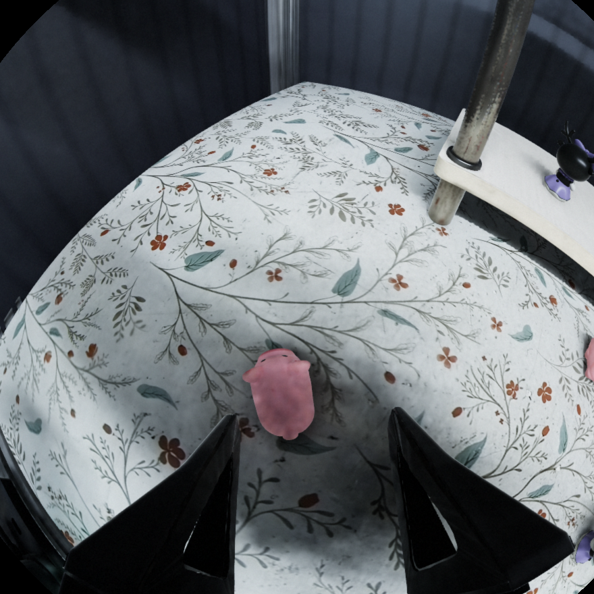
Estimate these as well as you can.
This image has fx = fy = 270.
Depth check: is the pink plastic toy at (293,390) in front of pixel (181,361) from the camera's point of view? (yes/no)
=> yes
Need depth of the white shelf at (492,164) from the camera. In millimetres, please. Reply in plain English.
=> Measured from the camera, the white shelf at (492,164) is 161 mm away.
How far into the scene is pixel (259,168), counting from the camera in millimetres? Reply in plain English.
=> The distance from the camera to pixel (259,168) is 255 mm.
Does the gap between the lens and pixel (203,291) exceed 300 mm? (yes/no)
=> no
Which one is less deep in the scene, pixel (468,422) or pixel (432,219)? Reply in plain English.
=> Looking at pixel (468,422) and pixel (432,219), the camera sits closer to pixel (468,422).
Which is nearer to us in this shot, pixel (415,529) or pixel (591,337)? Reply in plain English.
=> Of pixel (591,337) and pixel (415,529), the one nearer the lens is pixel (415,529).
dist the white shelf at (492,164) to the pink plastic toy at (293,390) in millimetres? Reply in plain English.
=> The distance from the white shelf at (492,164) to the pink plastic toy at (293,390) is 223 mm.
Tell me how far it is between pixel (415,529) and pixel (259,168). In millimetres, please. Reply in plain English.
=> The straight-line distance between pixel (415,529) and pixel (259,168) is 297 mm.
